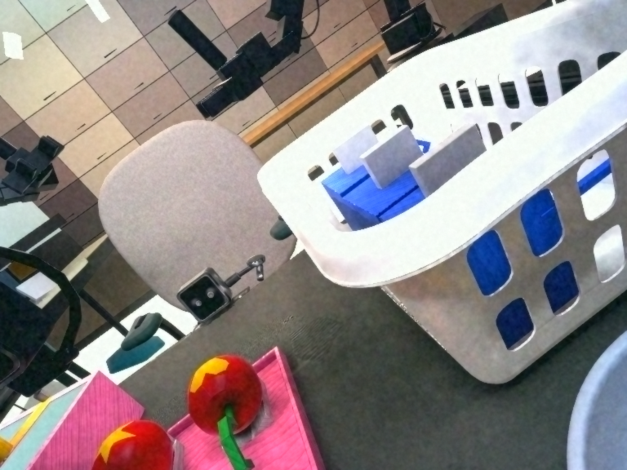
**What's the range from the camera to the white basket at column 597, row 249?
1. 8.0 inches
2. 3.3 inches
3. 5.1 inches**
1. 8.0 inches

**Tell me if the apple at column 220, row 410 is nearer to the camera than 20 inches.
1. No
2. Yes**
2. Yes

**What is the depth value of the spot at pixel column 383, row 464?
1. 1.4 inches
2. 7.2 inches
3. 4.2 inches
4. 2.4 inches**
2. 7.2 inches

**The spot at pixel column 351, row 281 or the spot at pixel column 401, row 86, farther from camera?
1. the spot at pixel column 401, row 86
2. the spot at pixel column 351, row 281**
1. the spot at pixel column 401, row 86

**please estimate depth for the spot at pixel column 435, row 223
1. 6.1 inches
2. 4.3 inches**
2. 4.3 inches

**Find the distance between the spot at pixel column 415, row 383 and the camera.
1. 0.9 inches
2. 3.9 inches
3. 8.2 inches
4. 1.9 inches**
3. 8.2 inches

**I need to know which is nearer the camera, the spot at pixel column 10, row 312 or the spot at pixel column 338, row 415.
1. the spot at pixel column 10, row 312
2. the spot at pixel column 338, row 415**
1. the spot at pixel column 10, row 312

